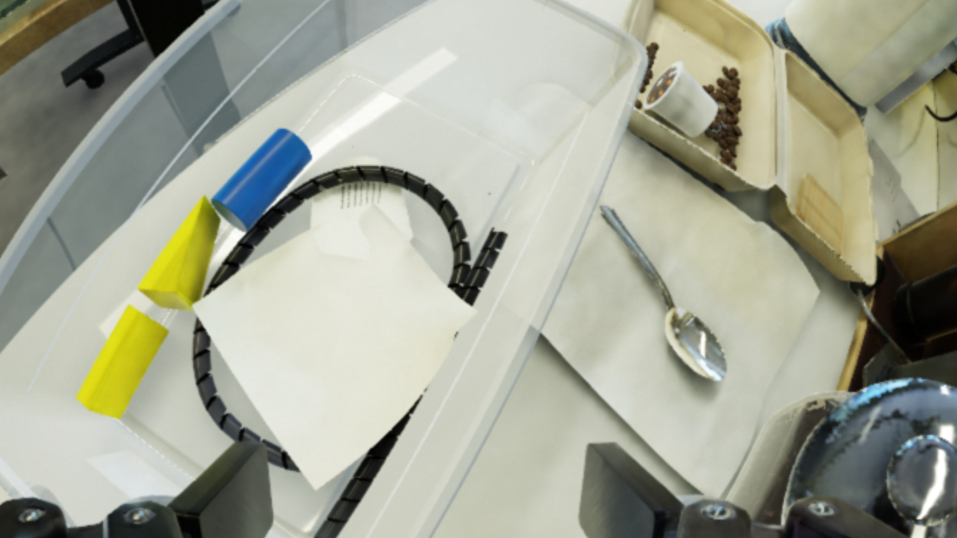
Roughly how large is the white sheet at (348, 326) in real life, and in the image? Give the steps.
True size ≈ 12.2 cm
Edges: (250, 400), (429, 266)
Size in pixels = √((429 − 250)² + (400 − 266)²) = 224 px
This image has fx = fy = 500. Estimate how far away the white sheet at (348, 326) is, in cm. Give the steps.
Depth = focal length × true size ÷ size in pixels = 500 × 12.2 ÷ 224 = 27.2 cm
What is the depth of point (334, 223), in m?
0.28
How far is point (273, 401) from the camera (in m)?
0.25
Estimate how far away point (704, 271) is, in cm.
31.2
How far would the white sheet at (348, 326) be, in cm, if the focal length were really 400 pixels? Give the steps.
Depth = focal length × true size ÷ size in pixels = 400 × 12.2 ÷ 224 = 21.8 cm
